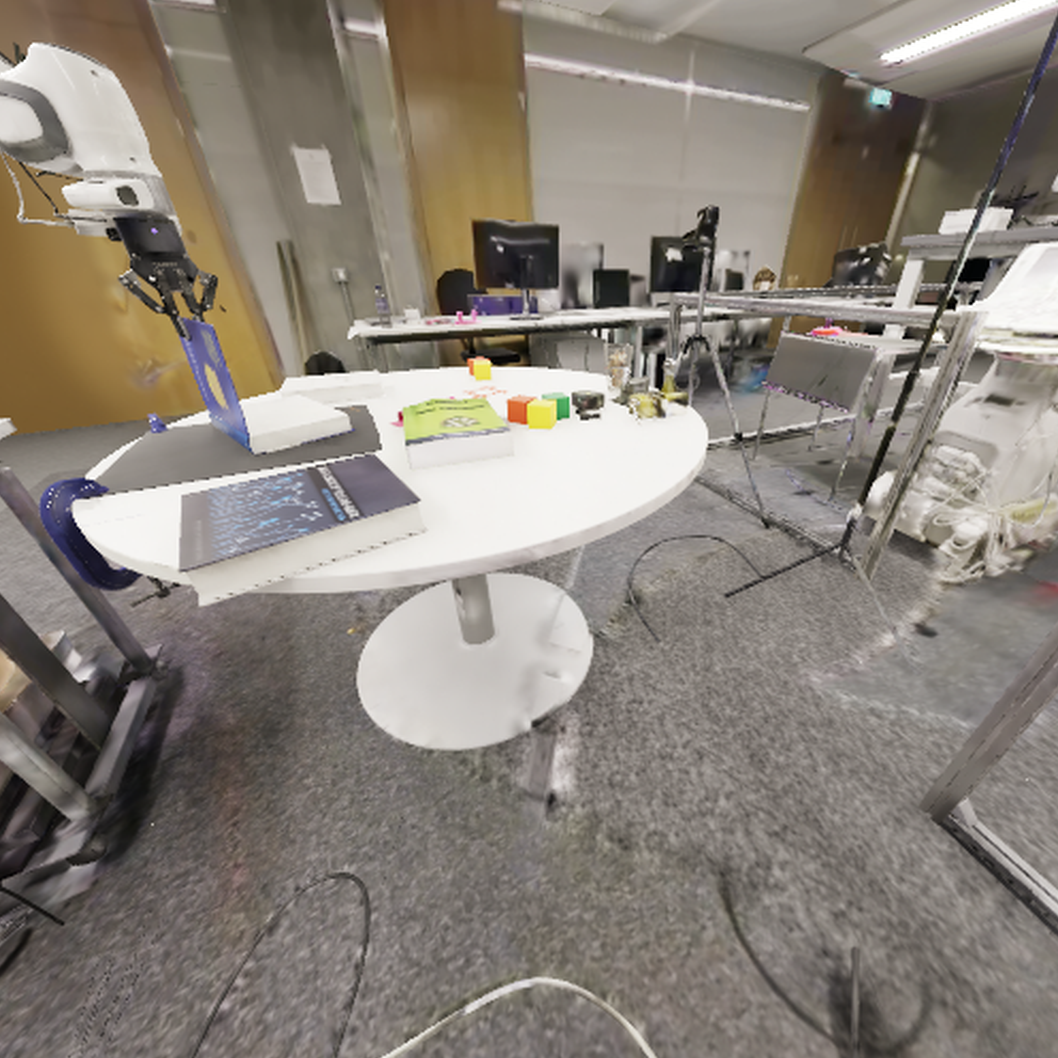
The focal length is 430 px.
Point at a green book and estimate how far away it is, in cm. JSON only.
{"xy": [455, 434], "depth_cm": 74.2}
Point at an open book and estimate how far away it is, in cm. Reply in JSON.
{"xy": [271, 419], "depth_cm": 85.2}
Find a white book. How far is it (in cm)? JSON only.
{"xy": [350, 389], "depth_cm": 111.3}
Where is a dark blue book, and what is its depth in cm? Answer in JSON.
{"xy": [329, 515], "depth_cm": 49.7}
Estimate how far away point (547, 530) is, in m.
0.556
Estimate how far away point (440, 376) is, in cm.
137.4
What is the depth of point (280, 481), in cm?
58.0
